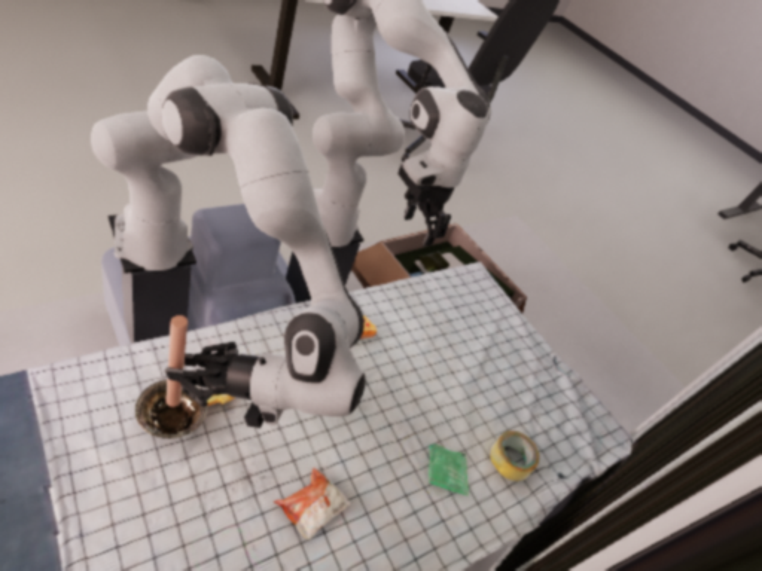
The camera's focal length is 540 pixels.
* **width of the yellow tape roll @ [506, 463] in scene:** 0.10 meters
* **further back: the yellow tape roll @ [506, 463] or the wooden stick @ [179, 324]:** The yellow tape roll
* **the green packet @ [451, 479] depth from viewpoint:** 1.15 meters
* **lens-to-crumpled wrapper @ [325, 507] distance:** 1.02 meters
